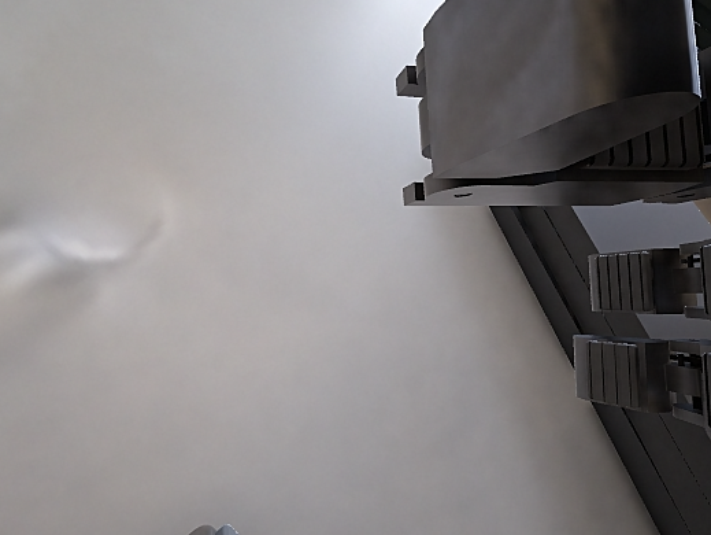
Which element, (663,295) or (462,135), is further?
(663,295)

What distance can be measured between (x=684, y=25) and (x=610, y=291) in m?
0.139

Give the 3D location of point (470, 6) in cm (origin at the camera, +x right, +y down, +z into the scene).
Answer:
(1.4, -3.3, 4.9)

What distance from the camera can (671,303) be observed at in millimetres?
142

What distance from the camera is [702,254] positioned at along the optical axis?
0.126 meters

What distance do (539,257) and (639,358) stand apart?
169mm

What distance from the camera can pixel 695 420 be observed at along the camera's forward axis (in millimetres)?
127

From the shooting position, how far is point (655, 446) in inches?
9.55

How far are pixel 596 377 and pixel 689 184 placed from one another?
0.092 meters

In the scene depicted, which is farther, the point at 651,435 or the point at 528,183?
the point at 651,435

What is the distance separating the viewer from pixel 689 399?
9.05 inches

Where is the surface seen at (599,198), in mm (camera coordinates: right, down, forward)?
(47, -14, 80)

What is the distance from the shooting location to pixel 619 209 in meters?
0.304

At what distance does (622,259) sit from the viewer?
0.149 m

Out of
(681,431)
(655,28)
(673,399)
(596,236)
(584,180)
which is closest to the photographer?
(655,28)

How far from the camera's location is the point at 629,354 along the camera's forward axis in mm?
137

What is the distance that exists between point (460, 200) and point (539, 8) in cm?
3.4

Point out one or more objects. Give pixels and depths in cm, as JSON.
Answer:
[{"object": "long dark grey slab", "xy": [688, 505], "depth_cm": 23.0}]
